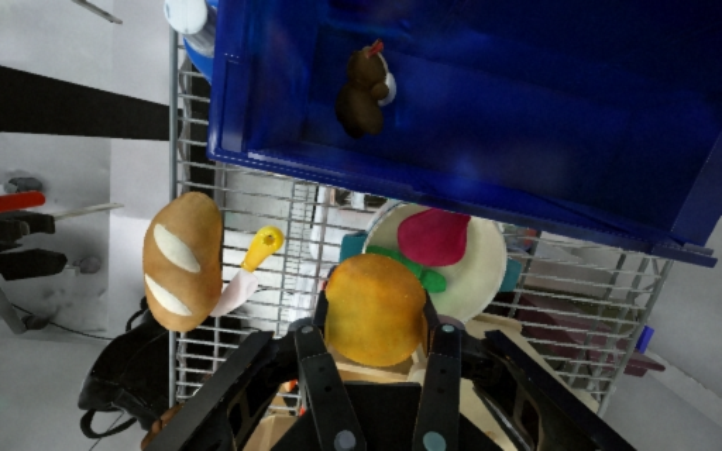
the yellow-orange toy fruit near [378, 289] camera range	0.145 metres.
lens-to-brown plush toy near [361, 82] distance	0.224 metres.
the toy knife near [243, 283] observed depth	0.294 metres.
the spot at pixel [19, 14] z distance from camera	0.849 metres.
depth at the brown toy bread loaf near [174, 244]	0.232 metres.
camera range to the spot at pixel [422, 216]	0.237 metres.
camera range to the spot at pixel [626, 427]	0.821 metres.
viewer distance to the spot at pixel [143, 169]	0.972 metres.
